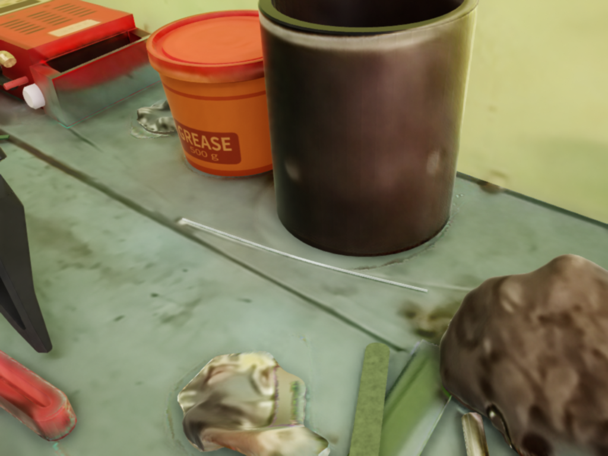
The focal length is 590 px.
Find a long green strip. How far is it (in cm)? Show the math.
Position in the image: (369, 395)
Opposite edges: (358, 398), (384, 401)
Apparent size = √((384 − 358)² + (401 − 398)²) = 26 px
True size ≈ 1.2 cm
Depth = focal length × true size / apparent size = 590 × 1.2 / 26 = 27.2 cm
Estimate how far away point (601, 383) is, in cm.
23.6
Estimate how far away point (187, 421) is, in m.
0.26
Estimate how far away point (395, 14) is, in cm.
38.4
